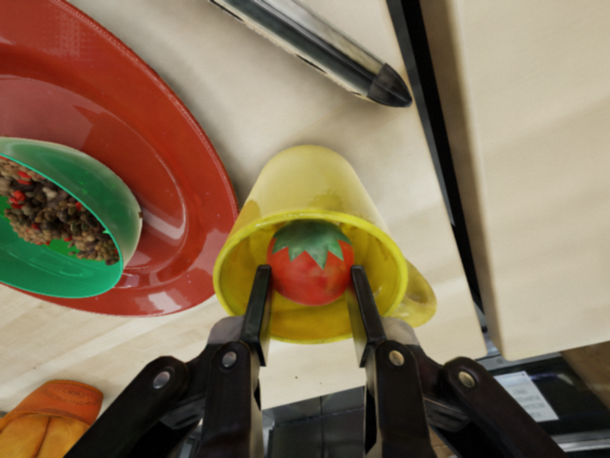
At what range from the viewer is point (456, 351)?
328 mm

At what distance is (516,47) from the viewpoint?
0.131m

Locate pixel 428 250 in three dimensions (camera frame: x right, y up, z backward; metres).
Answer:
(0.120, -0.021, -0.219)

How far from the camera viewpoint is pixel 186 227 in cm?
19.9

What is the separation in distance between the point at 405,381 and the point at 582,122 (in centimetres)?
21.7

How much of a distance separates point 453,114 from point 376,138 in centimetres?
6.4

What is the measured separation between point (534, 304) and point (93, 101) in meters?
0.454

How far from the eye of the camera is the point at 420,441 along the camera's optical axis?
5.1 cm

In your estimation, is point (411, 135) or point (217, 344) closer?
point (217, 344)

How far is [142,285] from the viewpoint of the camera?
0.227 m

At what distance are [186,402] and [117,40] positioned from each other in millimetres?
159

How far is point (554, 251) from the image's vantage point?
0.714 ft

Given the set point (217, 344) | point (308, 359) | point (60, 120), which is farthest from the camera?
point (308, 359)

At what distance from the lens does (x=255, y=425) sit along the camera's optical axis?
0.199 ft

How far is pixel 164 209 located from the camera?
0.188 meters

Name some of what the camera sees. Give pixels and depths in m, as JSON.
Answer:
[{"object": "orange bowl", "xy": [63, 401], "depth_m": 0.354}, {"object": "spirit level", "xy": [374, 84], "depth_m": 0.108}, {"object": "small red toy strawberry", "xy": [310, 250], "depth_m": 0.095}]

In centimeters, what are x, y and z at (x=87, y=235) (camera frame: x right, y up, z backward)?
(-17.4, -0.5, -18.1)

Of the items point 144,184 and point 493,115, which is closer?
point 493,115
